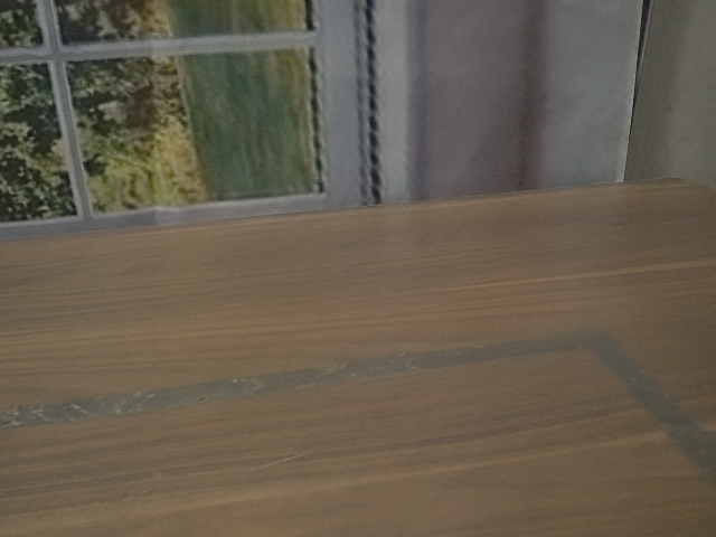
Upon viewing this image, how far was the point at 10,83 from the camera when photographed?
0.57 metres

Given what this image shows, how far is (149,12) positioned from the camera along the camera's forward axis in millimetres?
565

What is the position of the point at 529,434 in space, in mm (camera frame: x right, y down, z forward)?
(85, 82, 360)

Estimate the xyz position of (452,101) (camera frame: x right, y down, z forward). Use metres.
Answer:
(0.082, -0.146, 0.636)

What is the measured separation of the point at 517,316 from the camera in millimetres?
467

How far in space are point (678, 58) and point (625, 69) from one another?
0.10m

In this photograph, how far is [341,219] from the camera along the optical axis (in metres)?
0.63

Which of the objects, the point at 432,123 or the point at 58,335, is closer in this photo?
the point at 58,335

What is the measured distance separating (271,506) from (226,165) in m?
0.36

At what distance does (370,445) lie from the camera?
35.5cm

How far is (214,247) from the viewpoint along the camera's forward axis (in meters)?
0.58

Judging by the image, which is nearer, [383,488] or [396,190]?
[383,488]

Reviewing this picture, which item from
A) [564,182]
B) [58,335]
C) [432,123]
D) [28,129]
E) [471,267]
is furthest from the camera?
[564,182]

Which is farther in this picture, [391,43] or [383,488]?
[391,43]

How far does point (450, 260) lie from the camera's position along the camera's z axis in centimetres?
54.6

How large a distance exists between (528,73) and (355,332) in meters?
0.32

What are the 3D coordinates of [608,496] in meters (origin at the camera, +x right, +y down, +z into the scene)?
(0.110, 0.100, 0.320)

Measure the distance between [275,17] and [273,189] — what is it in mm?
143

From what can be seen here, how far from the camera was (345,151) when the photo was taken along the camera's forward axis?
0.64 meters

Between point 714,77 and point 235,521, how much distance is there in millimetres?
591

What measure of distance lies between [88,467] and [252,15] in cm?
37.7

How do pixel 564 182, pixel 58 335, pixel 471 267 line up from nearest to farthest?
pixel 58 335 < pixel 471 267 < pixel 564 182

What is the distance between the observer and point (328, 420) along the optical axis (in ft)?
1.23
